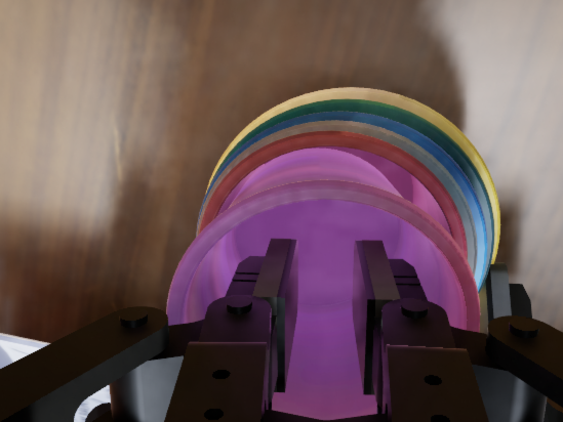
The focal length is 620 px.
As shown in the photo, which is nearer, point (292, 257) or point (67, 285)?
point (292, 257)

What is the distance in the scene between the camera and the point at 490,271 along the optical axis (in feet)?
0.592

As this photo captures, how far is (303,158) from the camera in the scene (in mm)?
160

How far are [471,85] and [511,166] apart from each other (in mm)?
32

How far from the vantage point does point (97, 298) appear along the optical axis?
25.0 centimetres

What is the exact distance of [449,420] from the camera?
78mm

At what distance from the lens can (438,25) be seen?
199 millimetres

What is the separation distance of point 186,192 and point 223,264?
66 millimetres

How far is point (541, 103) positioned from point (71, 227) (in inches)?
6.89

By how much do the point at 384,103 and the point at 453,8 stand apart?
2.26 inches

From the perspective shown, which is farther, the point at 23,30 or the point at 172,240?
the point at 172,240

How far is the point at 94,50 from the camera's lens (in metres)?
0.212

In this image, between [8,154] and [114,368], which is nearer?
[114,368]

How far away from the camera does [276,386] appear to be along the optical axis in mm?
131

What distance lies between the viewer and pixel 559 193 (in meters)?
0.217

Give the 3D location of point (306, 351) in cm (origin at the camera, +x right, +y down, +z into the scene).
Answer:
(0.7, 3.9, 17.3)

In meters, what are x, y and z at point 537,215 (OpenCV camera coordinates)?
(0.092, 0.002, 0.221)
